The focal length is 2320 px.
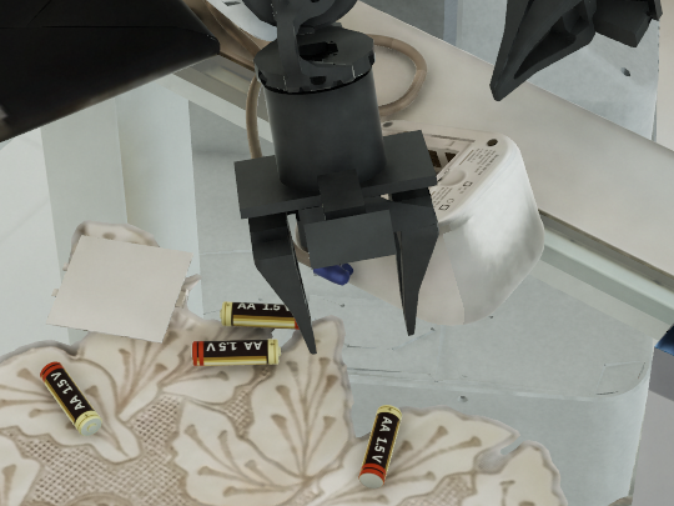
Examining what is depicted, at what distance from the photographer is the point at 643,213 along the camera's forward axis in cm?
140.4

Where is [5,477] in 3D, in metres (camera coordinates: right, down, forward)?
(-0.180, 0.122, 1.264)

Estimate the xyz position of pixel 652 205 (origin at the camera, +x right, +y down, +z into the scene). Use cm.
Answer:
(19.1, -2.9, 140.9)

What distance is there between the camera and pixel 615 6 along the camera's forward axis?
1.353 metres

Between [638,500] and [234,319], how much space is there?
272mm

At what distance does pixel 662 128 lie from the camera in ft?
8.613

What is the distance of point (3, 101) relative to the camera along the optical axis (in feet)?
4.753

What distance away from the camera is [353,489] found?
1257mm

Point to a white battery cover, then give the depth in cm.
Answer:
(140, 284), 135.7 cm

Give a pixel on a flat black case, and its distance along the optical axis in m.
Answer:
(55,18), 1.501 m

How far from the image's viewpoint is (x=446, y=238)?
1302 mm

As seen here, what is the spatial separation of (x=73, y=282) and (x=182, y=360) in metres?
0.088

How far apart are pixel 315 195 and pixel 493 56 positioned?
0.978m

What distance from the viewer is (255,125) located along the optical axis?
1448 mm

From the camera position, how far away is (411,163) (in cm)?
120.6

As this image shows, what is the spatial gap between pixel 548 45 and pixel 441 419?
0.233 m

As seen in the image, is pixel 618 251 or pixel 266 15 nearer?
pixel 266 15

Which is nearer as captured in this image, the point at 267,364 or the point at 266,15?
the point at 266,15

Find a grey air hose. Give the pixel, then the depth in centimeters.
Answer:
[387, 109], 145.8 centimeters

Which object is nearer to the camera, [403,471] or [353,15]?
[403,471]
